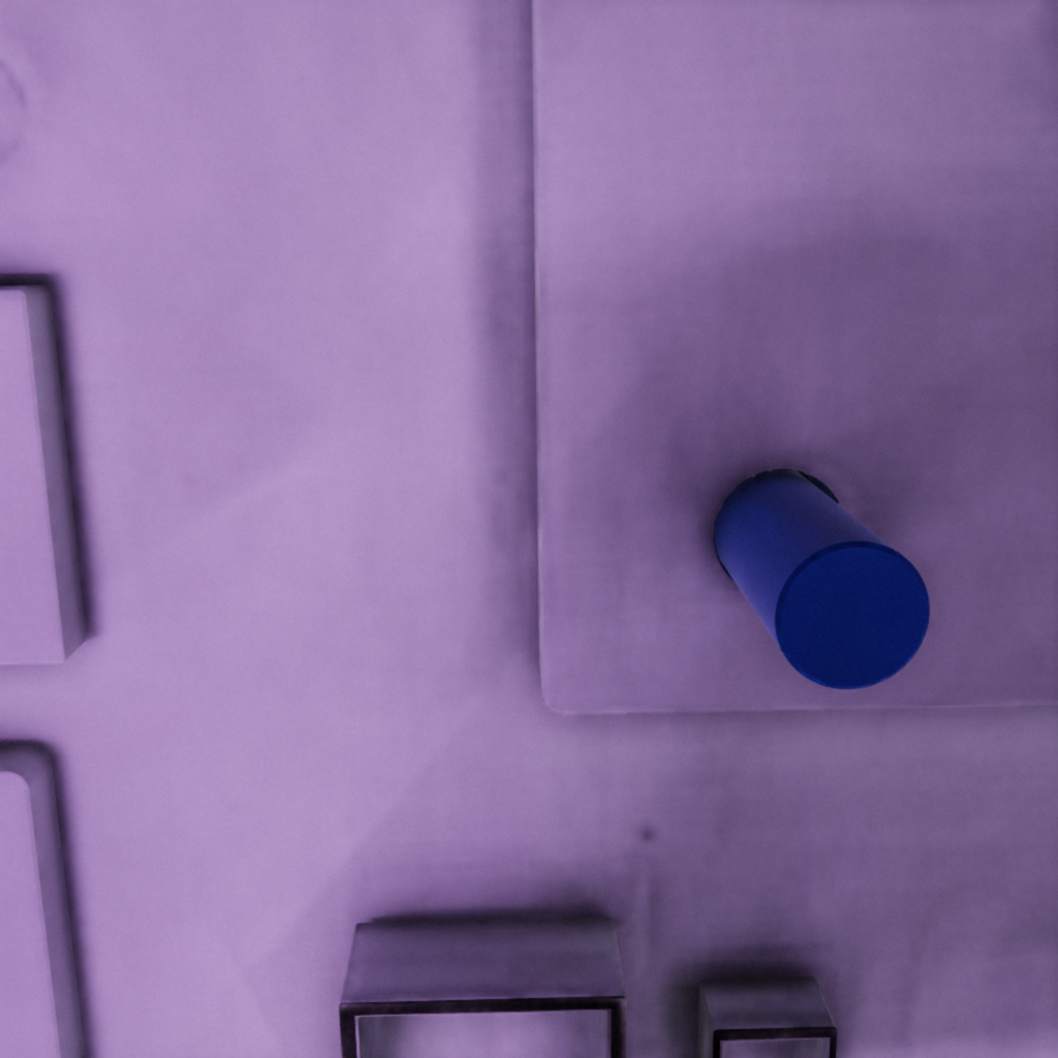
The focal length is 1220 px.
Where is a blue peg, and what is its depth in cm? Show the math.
Pixel: (823, 616)
Edge pixels: (771, 637), (862, 523)
Apparent size = sqrt((862 - 771)**2 + (637 - 523)**2) = 146 px
Physical size ~ 1.6 cm
Distance = focal length * physical size / apparent size = 1220 * 1.6 / 146 = 13.4 cm
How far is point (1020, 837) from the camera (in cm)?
18.5
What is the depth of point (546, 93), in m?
0.15
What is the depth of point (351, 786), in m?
0.18
